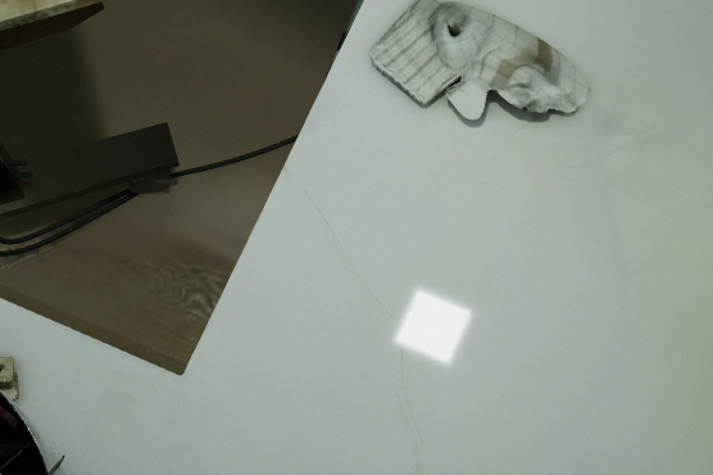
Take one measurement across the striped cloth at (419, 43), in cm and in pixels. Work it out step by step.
True size ≈ 9.5 cm
Opposite edges: (395, 22), (457, 78)
Size in the image = √((457 − 395)² + (78 − 22)²) = 84 px
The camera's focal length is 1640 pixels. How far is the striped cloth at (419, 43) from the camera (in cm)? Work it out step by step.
Depth = focal length × true size / size in the image = 1640 × 9.5 / 84 = 185.5 cm
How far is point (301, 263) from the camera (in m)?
1.71
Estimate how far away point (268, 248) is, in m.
1.72
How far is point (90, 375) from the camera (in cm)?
169.5
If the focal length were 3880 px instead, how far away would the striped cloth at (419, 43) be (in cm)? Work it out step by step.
Depth = focal length × true size / size in the image = 3880 × 9.5 / 84 = 438.8 cm
